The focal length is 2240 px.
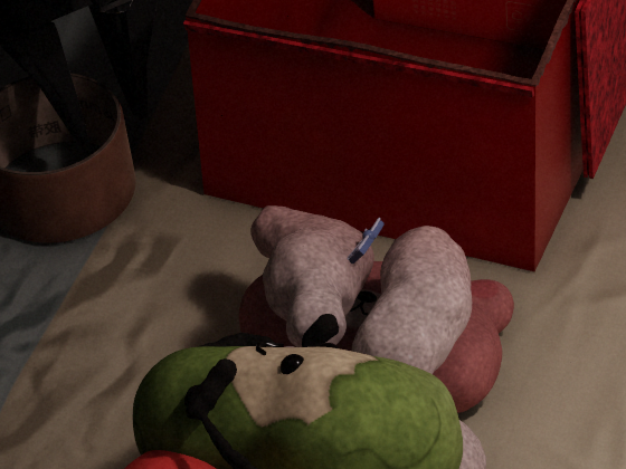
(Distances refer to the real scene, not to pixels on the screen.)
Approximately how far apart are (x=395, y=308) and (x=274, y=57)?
6.38 inches

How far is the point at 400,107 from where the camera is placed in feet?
3.47

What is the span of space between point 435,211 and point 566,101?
84mm

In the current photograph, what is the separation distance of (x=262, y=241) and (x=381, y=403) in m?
0.18

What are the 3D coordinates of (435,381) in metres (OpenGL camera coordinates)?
(0.050, -0.060, -0.918)

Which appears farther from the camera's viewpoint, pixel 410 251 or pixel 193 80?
pixel 193 80

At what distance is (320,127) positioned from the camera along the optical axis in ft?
3.58

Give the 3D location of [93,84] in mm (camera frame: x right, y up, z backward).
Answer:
(-114, 78, -1160)

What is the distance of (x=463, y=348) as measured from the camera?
101.8 cm

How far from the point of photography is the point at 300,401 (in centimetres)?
89.0

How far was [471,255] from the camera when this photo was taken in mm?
1111

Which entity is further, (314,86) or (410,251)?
(314,86)

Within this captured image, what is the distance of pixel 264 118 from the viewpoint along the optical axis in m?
1.10

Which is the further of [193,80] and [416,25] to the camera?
[416,25]

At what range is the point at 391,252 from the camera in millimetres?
1004

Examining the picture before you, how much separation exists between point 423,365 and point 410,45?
1.003ft

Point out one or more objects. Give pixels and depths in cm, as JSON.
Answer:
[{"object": "tape roll", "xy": [36, 210], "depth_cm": 112.8}, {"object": "green plush toy", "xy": [285, 401], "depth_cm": 89.4}]

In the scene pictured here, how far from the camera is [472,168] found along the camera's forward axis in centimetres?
106.7
